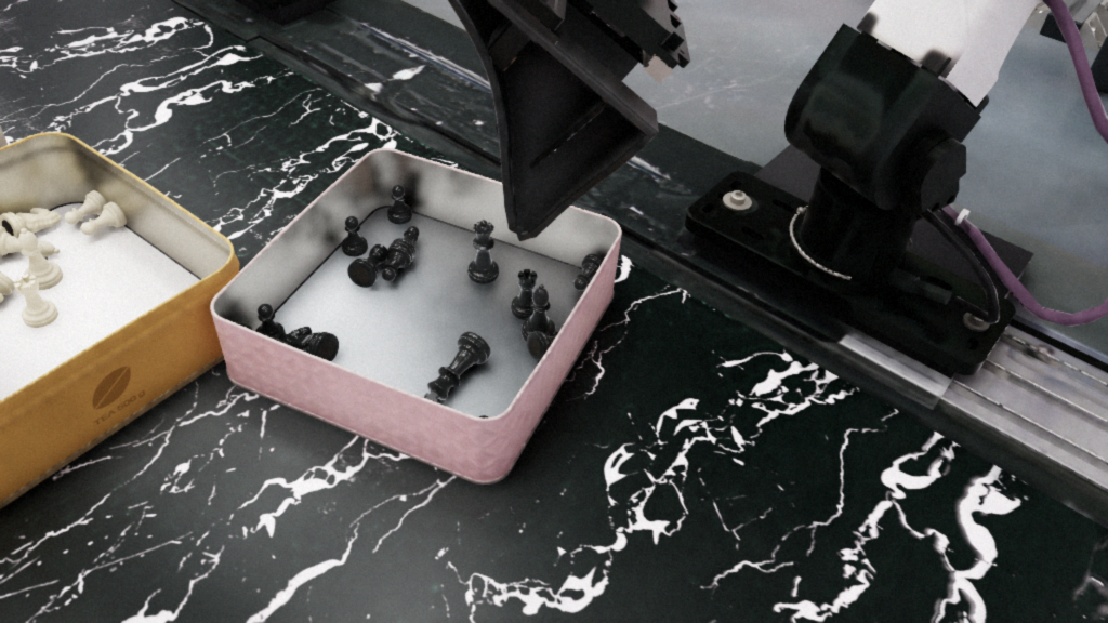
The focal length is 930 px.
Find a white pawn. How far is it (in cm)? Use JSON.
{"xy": [116, 214], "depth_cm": 57.2}
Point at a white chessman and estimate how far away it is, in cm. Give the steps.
Location: (49, 278)
Endpoints: (18, 240), (54, 286)
Apparent size = sqrt((54 - 18)^2 + (286 - 240)^2) = 58 px
Actual size: about 3.3 cm
Distance from the camera = focal length * actual size / apparent size = 930 * 3.3 / 58 = 52.9 cm
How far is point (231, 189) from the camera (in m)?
0.62
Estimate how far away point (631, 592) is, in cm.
42.8
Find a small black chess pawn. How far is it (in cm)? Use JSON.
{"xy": [354, 243], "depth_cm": 57.1}
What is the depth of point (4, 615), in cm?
40.3
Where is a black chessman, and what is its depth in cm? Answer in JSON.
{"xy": [480, 274], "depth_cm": 56.1}
